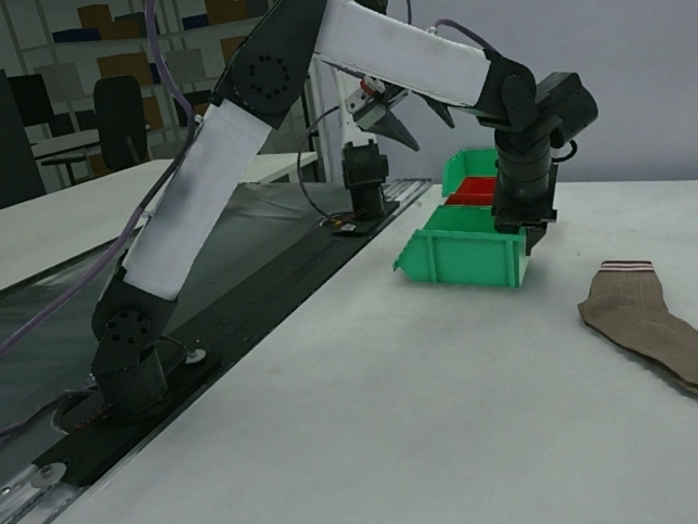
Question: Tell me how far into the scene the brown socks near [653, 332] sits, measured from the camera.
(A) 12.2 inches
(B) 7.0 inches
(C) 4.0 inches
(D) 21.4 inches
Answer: D

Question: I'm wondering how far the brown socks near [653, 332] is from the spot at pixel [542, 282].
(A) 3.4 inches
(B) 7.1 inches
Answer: B

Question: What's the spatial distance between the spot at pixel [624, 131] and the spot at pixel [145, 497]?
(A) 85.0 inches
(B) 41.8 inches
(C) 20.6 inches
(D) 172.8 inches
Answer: B

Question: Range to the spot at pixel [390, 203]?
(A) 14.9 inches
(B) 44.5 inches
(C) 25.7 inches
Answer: B

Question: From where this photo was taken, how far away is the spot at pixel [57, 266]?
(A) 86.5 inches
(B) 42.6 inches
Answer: B

